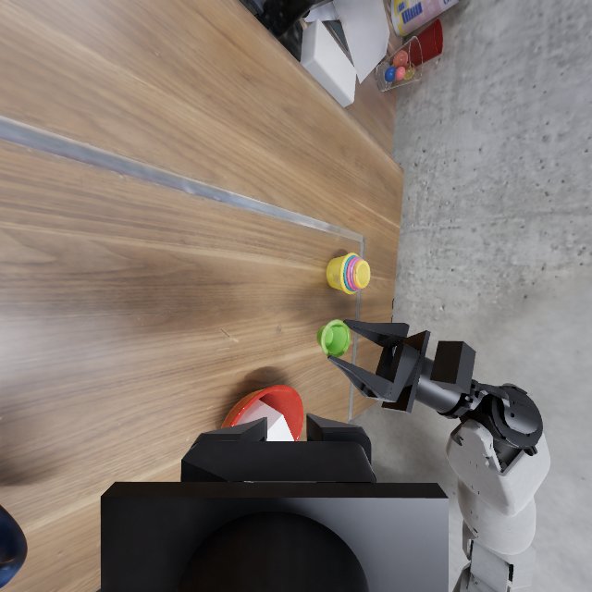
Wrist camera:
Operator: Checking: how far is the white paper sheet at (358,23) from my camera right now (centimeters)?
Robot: 60.7 cm
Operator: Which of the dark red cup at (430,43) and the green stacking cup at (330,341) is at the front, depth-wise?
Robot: The green stacking cup
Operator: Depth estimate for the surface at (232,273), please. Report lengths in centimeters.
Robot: 36.0 cm
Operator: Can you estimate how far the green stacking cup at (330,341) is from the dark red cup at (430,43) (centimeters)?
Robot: 86.0 cm
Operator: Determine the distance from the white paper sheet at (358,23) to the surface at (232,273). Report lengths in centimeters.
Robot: 73.7 cm
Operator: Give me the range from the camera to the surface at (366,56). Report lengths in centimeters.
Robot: 64.8 cm
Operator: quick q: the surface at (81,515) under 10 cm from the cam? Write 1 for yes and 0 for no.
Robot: 0
